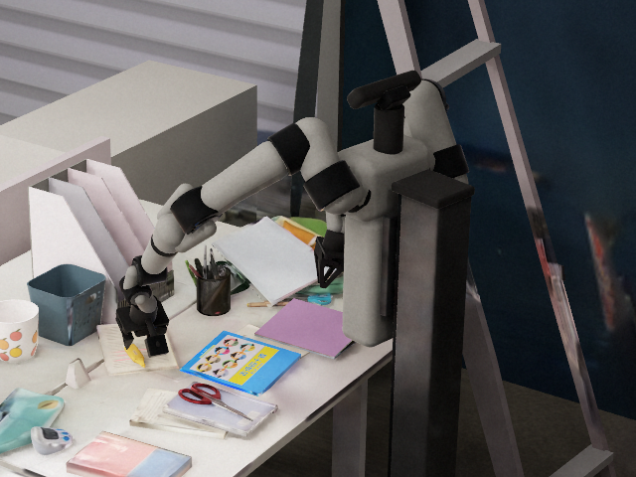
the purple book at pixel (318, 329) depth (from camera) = 4.00 meters
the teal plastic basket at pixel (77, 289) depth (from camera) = 4.04 meters
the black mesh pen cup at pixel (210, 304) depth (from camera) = 4.08 meters
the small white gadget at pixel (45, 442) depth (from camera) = 3.50 meters
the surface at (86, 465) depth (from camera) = 3.45 meters
